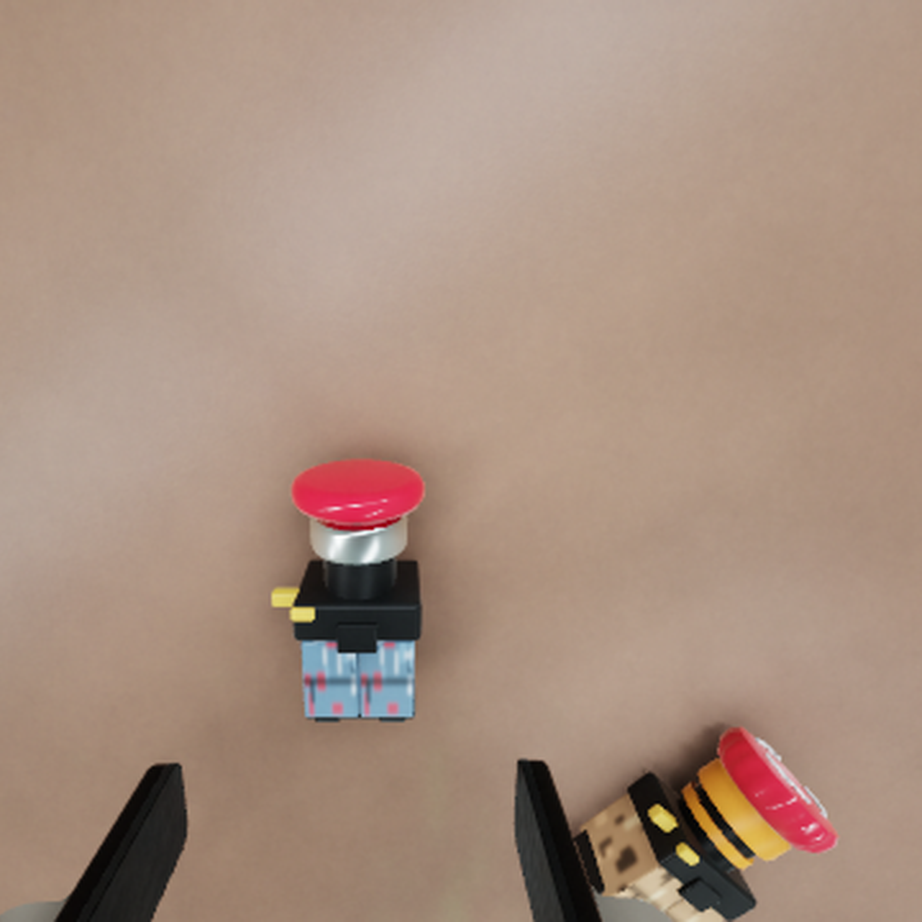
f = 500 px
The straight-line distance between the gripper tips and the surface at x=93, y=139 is 19.1 centimeters.
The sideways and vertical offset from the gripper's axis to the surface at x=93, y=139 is 8.1 centimeters left and 16.1 centimeters up.
